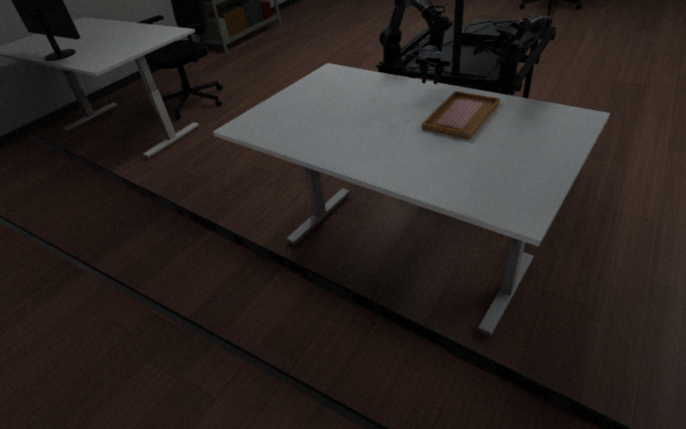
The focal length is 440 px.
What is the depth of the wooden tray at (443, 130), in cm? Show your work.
Real size ≈ 20.0 cm
Edge pixels: (421, 125), (470, 136)
Size in the image = √((470 - 421)² + (136 - 125)²) = 50 px
Depth = focal length × real size / size in the image = 440 × 20.0 / 50 = 176.0 cm
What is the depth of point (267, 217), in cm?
263.4
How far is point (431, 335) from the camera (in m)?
1.84
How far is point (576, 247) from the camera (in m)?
2.20
